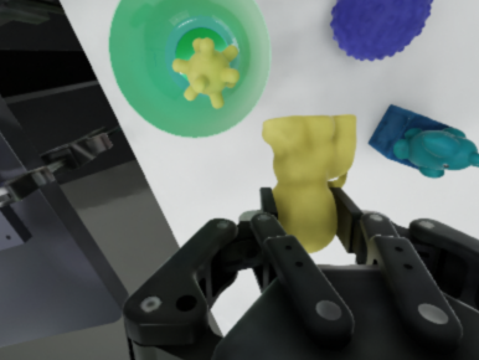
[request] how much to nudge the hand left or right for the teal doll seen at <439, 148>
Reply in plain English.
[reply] To line the gripper up with the teal doll seen at <439, 148>, it needs to move 13.7cm right.
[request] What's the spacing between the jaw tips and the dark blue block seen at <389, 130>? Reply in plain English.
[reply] The separation between the fingertips and the dark blue block measures 21.7cm.
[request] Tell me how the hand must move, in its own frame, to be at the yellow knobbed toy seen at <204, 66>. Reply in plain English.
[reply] Measured from the fingertips in the gripper frame, the yellow knobbed toy seen at <204, 66> lies 7.4cm left, 8.3cm up and 13.4cm forward.
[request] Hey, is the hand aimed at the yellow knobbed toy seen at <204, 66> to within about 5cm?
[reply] No
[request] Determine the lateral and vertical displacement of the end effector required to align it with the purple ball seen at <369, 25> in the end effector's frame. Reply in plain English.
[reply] To line the gripper up with the purple ball seen at <369, 25> in its own frame, it should move 7.4cm right and 11.6cm up.
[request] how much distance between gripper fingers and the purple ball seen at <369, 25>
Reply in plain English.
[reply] Straight-line range from the fingertips to the purple ball: 17.8cm.
